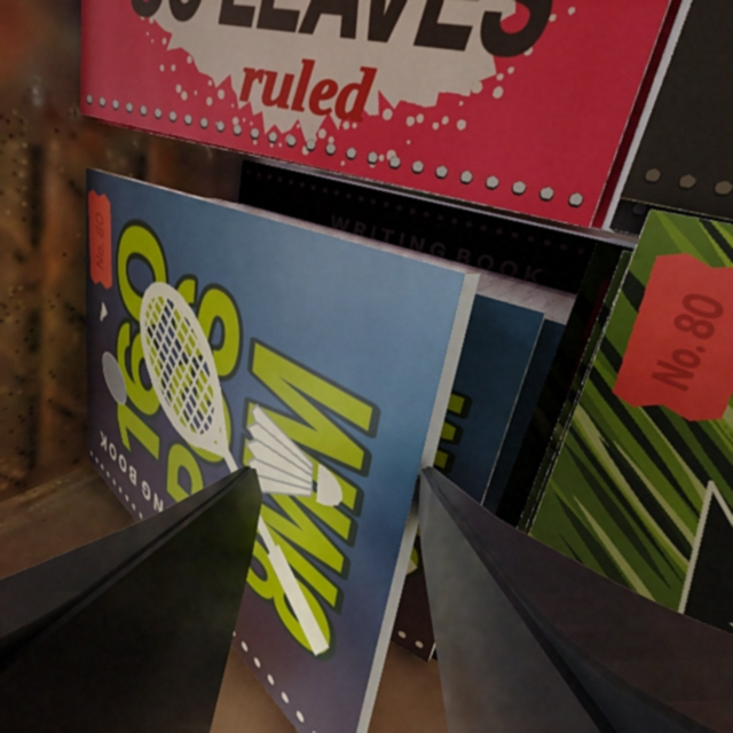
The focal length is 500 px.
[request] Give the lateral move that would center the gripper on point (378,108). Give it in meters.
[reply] 0.010m to the right
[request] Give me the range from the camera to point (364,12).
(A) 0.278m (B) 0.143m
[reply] B
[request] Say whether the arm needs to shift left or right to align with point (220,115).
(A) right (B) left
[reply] B
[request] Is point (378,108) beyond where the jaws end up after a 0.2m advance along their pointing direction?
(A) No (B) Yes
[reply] A
